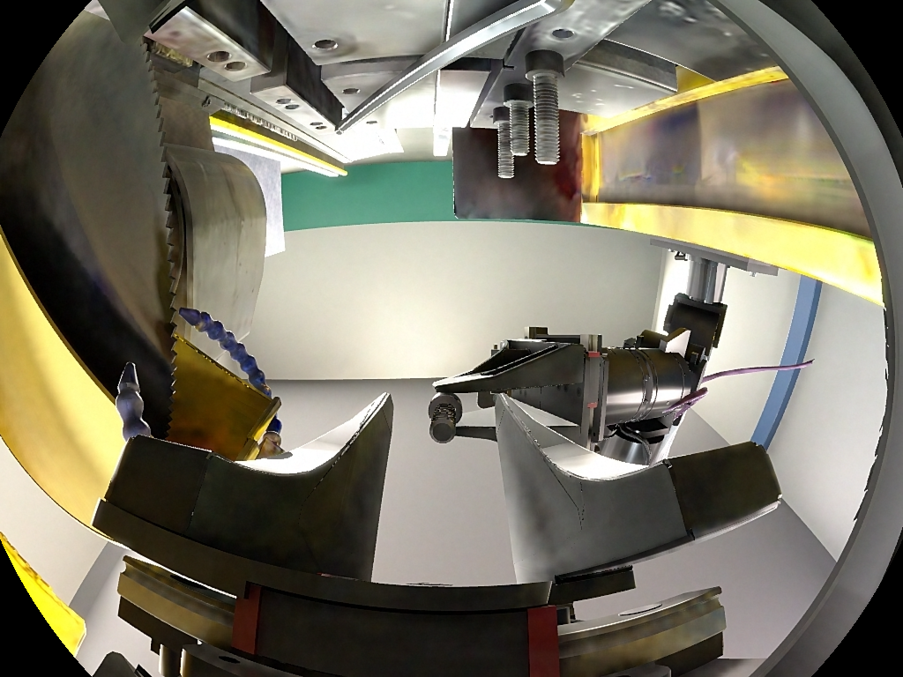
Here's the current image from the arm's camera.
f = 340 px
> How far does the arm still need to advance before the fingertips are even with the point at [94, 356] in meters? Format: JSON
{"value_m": 0.008}
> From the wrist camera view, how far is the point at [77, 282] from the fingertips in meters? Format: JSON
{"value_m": 0.252}
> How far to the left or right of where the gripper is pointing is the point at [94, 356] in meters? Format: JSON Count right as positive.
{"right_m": -0.245}
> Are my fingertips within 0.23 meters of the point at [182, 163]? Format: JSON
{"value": false}
